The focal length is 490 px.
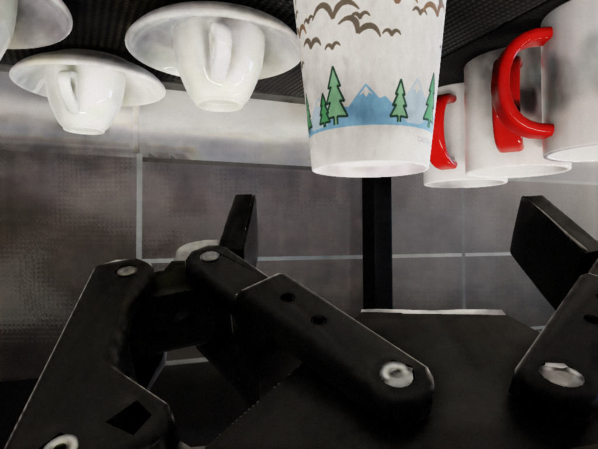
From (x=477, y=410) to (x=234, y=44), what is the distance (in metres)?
0.286

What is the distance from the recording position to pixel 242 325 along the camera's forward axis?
3.97 inches

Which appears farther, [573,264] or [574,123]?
[574,123]

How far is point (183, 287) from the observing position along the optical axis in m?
0.116

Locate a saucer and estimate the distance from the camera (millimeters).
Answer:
(280, 51), 360 millimeters

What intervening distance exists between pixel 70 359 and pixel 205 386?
35.8cm

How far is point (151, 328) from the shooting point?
4.48 inches

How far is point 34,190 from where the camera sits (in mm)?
453

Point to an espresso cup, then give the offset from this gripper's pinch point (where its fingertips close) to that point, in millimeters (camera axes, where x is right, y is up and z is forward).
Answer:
(226, 68), offset (-74, 90, 130)

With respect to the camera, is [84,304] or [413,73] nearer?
[84,304]

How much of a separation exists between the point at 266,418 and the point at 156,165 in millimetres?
446

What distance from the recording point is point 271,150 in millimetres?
540

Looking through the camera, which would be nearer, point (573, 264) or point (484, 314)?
point (484, 314)

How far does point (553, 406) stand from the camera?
0.073 meters

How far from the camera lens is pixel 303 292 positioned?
96 millimetres

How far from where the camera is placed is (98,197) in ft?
1.552

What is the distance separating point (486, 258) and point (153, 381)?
23.72 inches

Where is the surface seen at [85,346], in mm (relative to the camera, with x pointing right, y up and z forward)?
(-39, -22, 90)

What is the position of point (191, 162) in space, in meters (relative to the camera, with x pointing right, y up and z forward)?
(-0.111, 0.064, 0.507)
